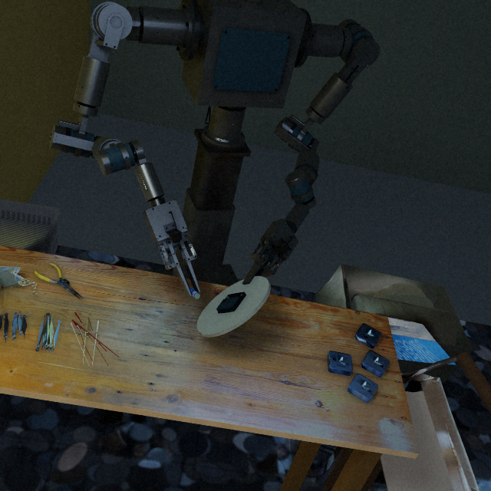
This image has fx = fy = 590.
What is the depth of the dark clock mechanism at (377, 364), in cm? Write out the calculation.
True size ≈ 6.1 cm
Edges: (364, 357), (385, 369)
Apparent size = √((385 - 364)² + (369 - 357)²) = 24 px
Depth = focal length × true size / apparent size = 590 × 6.1 / 24 = 150.0 cm
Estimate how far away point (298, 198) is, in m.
1.666
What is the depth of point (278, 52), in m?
1.645
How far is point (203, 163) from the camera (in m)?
1.875
